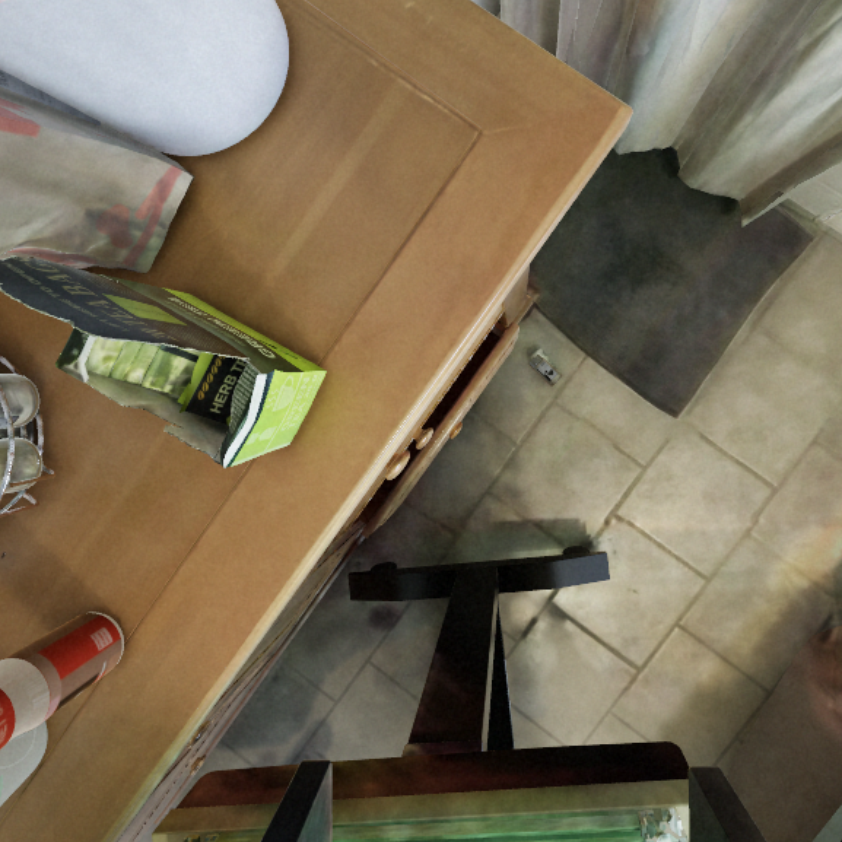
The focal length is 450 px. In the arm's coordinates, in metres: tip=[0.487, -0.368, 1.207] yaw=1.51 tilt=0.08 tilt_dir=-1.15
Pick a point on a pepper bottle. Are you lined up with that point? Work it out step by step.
Pepper bottle: pixel (13, 709)
Spot straight below the gripper: (514, 418)
Error right in the image ≈ -0.324 m
Error up in the image ≈ -0.111 m
Image right, in the arm's axes = (cos(yaw), sin(yaw)) = (cos(1.51), sin(1.51)) = (0.061, 0.998)
Image up, in the arm's axes = (-sin(yaw), cos(yaw)) = (-0.998, 0.061)
Move = error right * image right + error up * image up = -0.324 * (0.061, 0.998) + (-0.111) * (-0.998, 0.061) = (0.091, -0.330) m
Goal = tip + move = (0.487, -0.368) + (0.091, -0.330) = (0.578, -0.698) m
Distance to move = sqrt(0.091^2 + (-0.330)^2) = 0.342 m
Lined up (within 0.02 m)? 0.342 >= 0.02, so no
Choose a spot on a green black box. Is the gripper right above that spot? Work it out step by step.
Green black box: pixel (165, 334)
Spot straight below the gripper: (514, 418)
Error right in the image ≈ -0.177 m
Error up in the image ≈ 0.126 m
Image right, in the arm's axes = (cos(yaw), sin(yaw)) = (cos(1.51), sin(1.51)) = (0.061, 0.998)
Image up, in the arm's axes = (-sin(yaw), cos(yaw)) = (-0.998, 0.061)
Move = error right * image right + error up * image up = -0.177 * (0.061, 0.998) + 0.126 * (-0.998, 0.061) = (-0.137, -0.169) m
Goal = tip + move = (0.487, -0.368) + (-0.137, -0.169) = (0.350, -0.537) m
Distance to move = sqrt((-0.137)^2 + (-0.169)^2) = 0.218 m
Lined up (within 0.02 m)? 0.218 >= 0.02, so no
